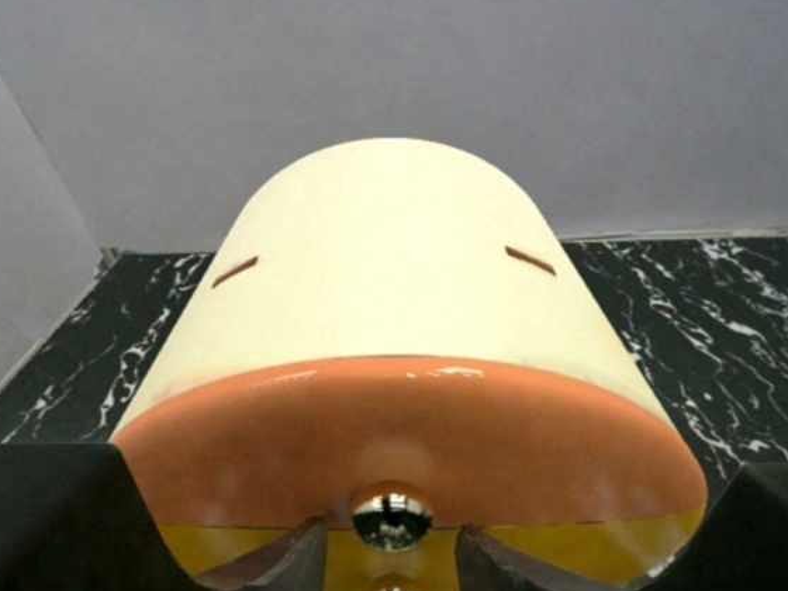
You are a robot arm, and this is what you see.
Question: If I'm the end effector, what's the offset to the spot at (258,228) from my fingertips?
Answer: 5.9 cm left, 6.9 cm up, 8.3 cm forward

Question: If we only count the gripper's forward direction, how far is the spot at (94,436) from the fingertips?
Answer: 19.9 cm

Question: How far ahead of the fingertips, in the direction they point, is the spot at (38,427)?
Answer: 20.9 cm

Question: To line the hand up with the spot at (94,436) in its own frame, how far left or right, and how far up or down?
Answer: 26.0 cm left, 14.5 cm down

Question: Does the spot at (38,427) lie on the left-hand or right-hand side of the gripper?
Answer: left

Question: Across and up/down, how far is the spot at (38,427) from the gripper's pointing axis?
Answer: 31.8 cm left, 14.3 cm down

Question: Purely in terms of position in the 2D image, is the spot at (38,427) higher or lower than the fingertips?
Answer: higher

